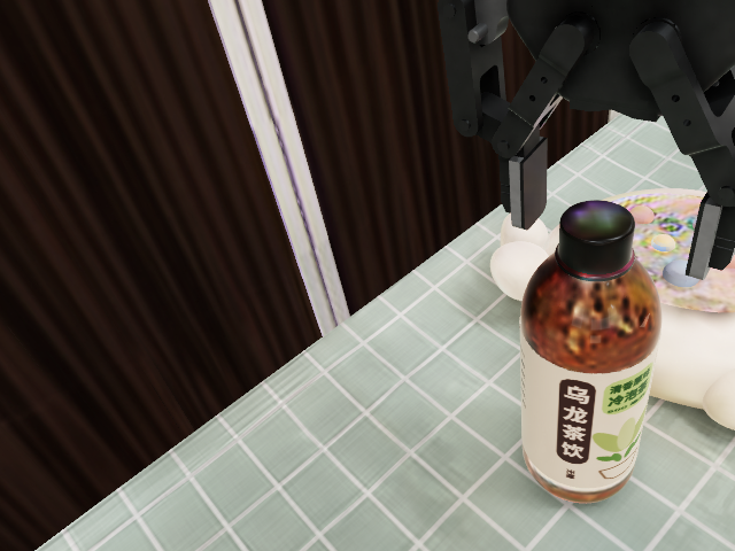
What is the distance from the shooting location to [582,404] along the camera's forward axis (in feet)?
0.991

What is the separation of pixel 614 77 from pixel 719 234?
7.1 centimetres

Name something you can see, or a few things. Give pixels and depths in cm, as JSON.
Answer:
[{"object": "brown tea bottle", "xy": [596, 371], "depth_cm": 28.5}]

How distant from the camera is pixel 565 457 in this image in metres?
0.336

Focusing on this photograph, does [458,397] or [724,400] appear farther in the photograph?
[458,397]

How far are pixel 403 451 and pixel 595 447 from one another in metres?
0.136

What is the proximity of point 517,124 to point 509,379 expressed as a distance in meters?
0.242

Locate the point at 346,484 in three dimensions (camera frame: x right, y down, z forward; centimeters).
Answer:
(-1.4, 13.5, 40.7)

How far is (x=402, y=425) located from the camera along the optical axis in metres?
0.433

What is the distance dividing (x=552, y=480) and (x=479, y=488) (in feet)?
0.165

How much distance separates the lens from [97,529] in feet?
1.309

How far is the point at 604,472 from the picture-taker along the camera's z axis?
34.0cm

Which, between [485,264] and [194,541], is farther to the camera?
[485,264]

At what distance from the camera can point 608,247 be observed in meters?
0.259

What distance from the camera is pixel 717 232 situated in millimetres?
231

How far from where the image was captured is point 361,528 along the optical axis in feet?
1.259

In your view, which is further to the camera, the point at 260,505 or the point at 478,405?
the point at 478,405

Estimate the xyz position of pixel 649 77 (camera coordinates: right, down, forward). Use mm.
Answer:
(89, -62, 199)
